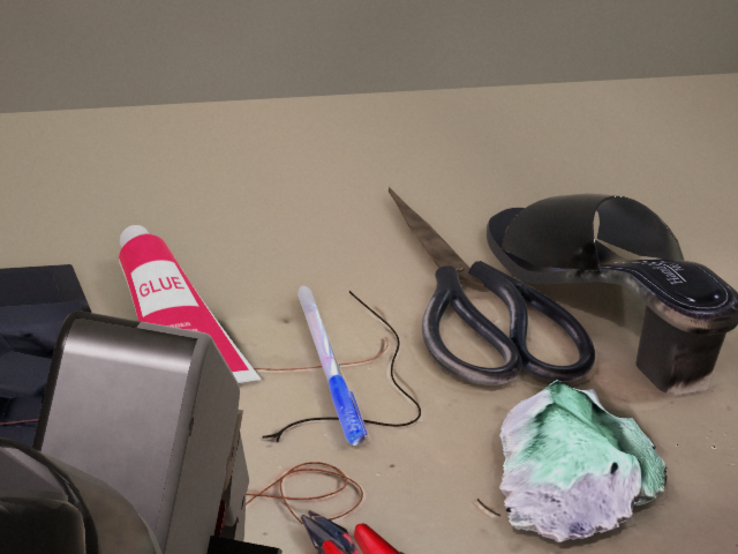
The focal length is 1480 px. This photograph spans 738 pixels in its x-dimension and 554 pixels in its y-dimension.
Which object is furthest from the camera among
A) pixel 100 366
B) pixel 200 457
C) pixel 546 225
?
pixel 546 225

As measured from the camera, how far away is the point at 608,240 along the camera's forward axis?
1.014 m

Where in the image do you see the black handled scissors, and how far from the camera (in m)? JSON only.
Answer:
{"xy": [512, 345], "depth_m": 0.893}

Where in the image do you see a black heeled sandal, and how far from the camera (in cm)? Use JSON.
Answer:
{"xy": [557, 225], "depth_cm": 94.5}

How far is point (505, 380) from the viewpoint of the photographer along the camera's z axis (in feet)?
2.852

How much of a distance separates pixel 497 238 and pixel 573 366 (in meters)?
0.154

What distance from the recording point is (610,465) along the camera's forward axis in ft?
2.558

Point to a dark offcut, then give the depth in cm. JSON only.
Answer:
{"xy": [10, 375], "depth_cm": 79.4}

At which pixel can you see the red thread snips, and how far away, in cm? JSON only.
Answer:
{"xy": [318, 533], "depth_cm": 73.3}

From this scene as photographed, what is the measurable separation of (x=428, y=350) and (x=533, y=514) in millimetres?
155

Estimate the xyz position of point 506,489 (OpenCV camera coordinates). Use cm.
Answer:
(7.3, 11.2, 78.1)

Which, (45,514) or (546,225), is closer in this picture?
(45,514)

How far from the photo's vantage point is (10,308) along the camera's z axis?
847 mm

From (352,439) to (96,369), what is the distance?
41.6cm

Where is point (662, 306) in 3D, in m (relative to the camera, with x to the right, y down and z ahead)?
(0.171, 0.017, 0.865)

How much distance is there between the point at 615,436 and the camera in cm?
81.7

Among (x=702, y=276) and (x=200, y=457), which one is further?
(x=702, y=276)

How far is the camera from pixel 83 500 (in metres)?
0.277

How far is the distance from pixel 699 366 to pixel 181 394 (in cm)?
54.9

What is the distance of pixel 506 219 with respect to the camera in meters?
1.031

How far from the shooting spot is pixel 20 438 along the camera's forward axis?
75.7 cm
